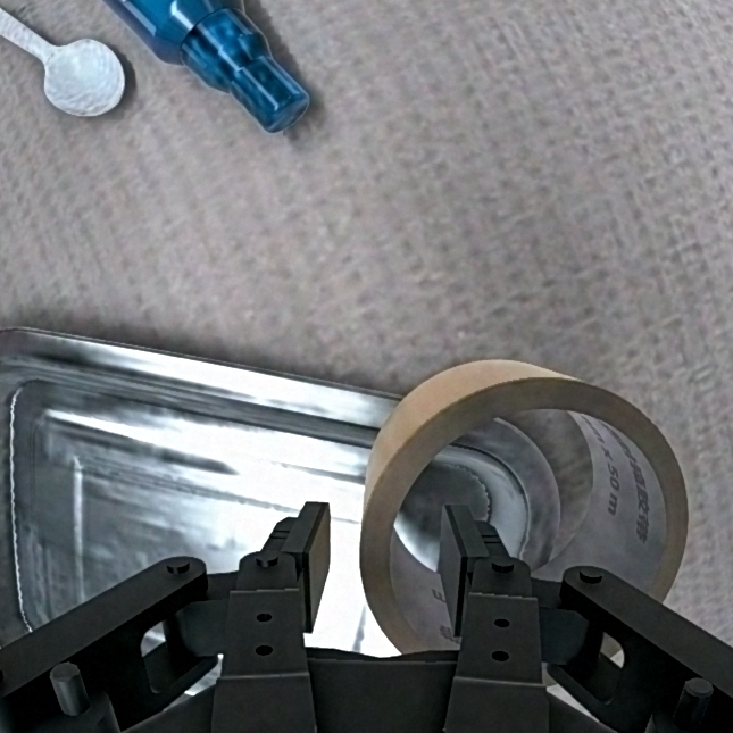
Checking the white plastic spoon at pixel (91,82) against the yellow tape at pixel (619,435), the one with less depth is the yellow tape.
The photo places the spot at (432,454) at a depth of 12.4 centimeters.
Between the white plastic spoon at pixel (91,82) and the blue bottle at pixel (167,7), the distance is 6.4 centimeters.
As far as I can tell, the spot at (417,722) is 6.0 centimeters from the camera.
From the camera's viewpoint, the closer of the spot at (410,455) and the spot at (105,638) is the spot at (105,638).
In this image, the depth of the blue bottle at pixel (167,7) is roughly 15.1 centimeters.
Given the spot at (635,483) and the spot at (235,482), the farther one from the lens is the spot at (235,482).
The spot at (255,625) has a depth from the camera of 7.4 centimeters.
